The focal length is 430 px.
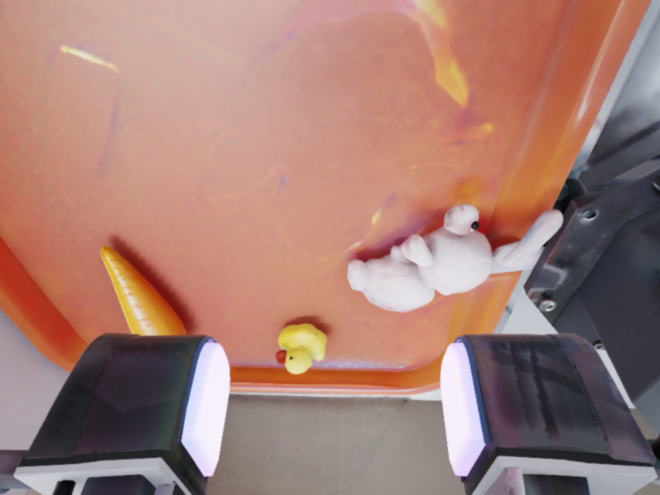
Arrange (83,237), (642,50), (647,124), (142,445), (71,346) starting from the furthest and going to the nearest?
1. (71,346)
2. (83,237)
3. (647,124)
4. (642,50)
5. (142,445)

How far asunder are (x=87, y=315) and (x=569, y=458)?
29.4cm

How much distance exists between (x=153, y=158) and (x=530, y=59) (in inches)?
6.51

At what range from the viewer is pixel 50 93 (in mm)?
180

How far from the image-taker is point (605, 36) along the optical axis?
0.143 meters

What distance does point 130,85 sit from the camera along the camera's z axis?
17.6 centimetres

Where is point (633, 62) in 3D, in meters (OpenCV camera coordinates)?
(0.122, -0.075, 0.169)

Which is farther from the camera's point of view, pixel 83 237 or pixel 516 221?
pixel 83 237

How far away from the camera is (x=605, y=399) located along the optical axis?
8.4 cm

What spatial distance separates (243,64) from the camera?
169 millimetres

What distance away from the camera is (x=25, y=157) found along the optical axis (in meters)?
0.203

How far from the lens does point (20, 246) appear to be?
0.245m

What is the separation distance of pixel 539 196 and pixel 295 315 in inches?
6.44

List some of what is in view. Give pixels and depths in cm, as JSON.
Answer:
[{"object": "pink plush animal", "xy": [425, 271], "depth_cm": 21.2}, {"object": "yellow duck", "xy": [300, 353], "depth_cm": 27.1}, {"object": "carrot", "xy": [144, 313], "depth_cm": 24.8}]

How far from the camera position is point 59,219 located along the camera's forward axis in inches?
9.03

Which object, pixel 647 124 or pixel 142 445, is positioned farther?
pixel 647 124

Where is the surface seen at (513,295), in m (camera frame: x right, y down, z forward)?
(0.118, 0.031, 0.273)

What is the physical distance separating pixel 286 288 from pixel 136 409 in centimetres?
17.8
